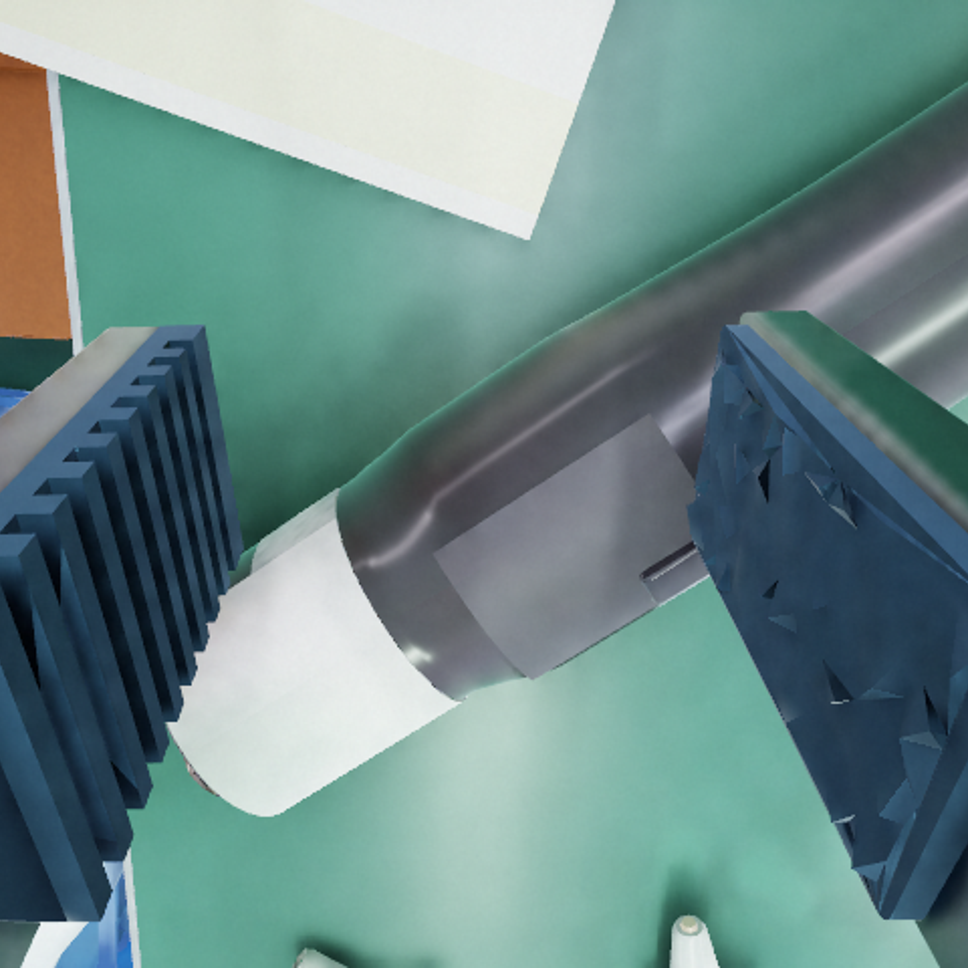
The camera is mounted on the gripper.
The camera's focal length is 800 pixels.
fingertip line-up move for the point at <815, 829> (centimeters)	7.7 right / 11.1 down
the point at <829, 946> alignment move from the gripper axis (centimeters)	8.5 right / 14.2 down
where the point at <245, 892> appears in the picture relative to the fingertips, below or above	below
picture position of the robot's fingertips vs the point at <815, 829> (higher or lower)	higher
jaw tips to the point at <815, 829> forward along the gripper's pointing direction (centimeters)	4.1
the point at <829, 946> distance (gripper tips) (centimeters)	16.9
